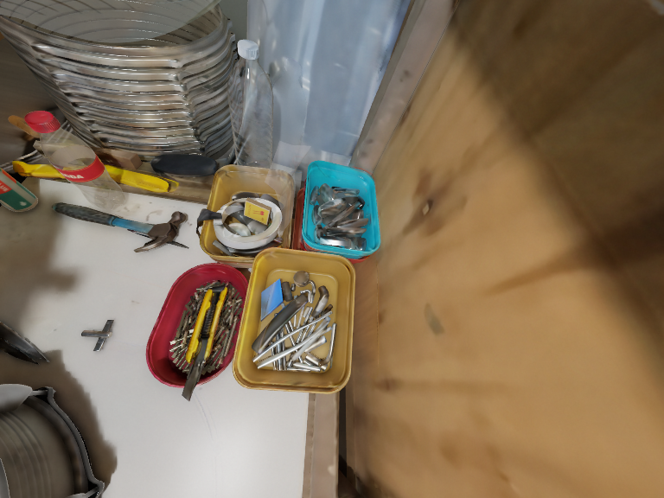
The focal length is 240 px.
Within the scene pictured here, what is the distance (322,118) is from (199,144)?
0.938 feet

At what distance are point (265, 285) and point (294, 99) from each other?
1.262ft

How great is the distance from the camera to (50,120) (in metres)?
0.341

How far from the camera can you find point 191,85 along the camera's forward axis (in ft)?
1.484

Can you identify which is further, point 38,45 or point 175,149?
point 175,149

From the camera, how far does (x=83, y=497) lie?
268mm

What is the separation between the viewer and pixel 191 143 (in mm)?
533

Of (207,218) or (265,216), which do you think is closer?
(207,218)

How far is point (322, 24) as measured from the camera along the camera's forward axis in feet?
1.289

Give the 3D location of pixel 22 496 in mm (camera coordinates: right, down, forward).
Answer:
(-303, 243, 235)

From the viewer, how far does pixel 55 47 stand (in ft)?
1.164

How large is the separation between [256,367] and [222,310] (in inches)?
5.09

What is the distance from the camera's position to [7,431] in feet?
0.850

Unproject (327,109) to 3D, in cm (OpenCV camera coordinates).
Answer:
(-1.0, -29.0, 49.8)

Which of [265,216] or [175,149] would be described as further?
[175,149]

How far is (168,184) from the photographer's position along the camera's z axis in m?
0.510

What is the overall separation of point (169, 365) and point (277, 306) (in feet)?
0.633

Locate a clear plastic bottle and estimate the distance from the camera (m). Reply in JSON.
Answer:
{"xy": [245, 109], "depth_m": 0.407}

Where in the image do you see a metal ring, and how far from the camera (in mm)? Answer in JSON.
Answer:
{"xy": [190, 114], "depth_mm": 478}
